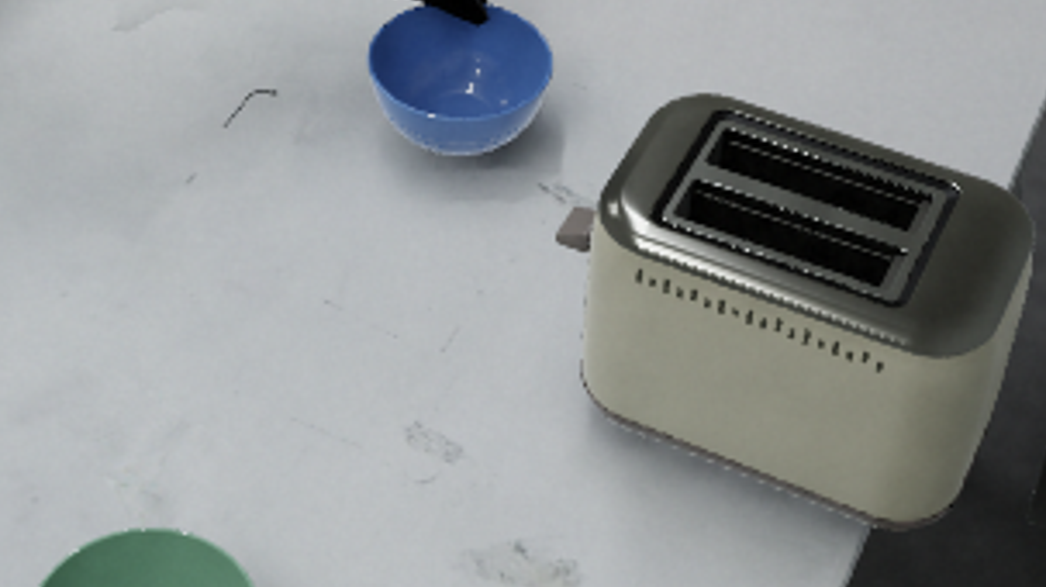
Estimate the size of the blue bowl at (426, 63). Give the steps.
True size ≈ 12.8 cm
Edges: (370, 79), (551, 79)
Apparent size = 551 − 370 = 181 px
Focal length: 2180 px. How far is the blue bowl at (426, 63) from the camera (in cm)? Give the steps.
Depth = focal length × true size ÷ apparent size = 2180 × 12.8 ÷ 181 = 154.2 cm
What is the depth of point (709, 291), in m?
1.217
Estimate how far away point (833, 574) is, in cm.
126.5
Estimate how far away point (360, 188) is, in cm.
152.5
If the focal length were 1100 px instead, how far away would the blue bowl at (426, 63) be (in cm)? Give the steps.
Depth = focal length × true size ÷ apparent size = 1100 × 12.8 ÷ 181 = 77.8 cm
